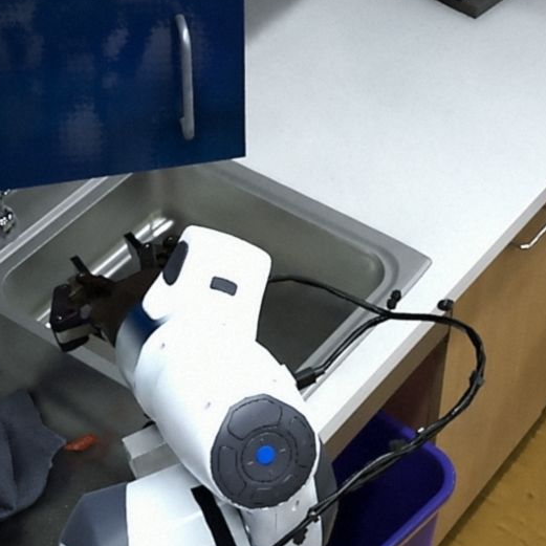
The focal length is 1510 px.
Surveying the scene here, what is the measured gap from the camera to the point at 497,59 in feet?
7.754

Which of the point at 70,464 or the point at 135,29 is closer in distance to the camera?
the point at 135,29

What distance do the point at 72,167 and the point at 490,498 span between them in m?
1.743

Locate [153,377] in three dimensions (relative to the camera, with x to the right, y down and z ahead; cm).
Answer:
(-7.8, 6.8, 98.0)

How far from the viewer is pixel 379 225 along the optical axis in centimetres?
208.1

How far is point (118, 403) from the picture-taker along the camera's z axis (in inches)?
74.94

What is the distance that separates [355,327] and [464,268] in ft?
0.624

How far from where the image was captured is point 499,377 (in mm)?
2494

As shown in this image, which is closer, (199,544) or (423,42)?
(199,544)

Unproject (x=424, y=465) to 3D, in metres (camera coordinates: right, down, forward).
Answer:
(0.231, 0.293, 2.286)

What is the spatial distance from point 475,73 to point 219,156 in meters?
1.128

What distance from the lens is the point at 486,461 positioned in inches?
104.40

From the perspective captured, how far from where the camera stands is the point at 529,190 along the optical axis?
2.137m

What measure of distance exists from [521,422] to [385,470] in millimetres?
1807

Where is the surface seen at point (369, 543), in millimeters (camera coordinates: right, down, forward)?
(160, 450, 2502)

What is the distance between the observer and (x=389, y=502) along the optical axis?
2402 mm

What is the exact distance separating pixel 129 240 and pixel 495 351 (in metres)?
1.309

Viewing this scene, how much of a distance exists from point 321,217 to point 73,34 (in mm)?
950

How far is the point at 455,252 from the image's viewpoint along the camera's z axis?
2.044m

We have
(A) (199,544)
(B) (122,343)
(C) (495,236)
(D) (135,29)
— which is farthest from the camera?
(C) (495,236)

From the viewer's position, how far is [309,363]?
1900mm

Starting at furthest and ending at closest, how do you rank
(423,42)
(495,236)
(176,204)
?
(423,42) > (176,204) > (495,236)

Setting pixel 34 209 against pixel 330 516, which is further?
pixel 34 209
